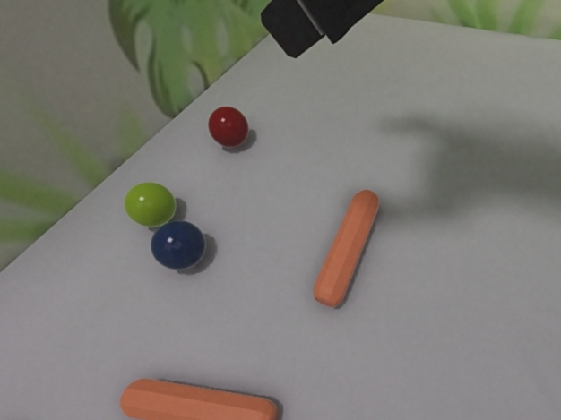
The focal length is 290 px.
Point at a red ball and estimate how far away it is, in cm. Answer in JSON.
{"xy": [232, 132], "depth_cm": 24.5}
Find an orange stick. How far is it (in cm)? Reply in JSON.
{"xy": [212, 407], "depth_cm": 14.7}
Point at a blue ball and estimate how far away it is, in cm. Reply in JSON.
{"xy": [170, 240], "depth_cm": 18.5}
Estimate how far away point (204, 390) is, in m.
0.155
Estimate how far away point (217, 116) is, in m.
0.242
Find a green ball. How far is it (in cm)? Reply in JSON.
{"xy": [158, 211], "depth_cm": 21.3}
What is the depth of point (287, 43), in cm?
10.6
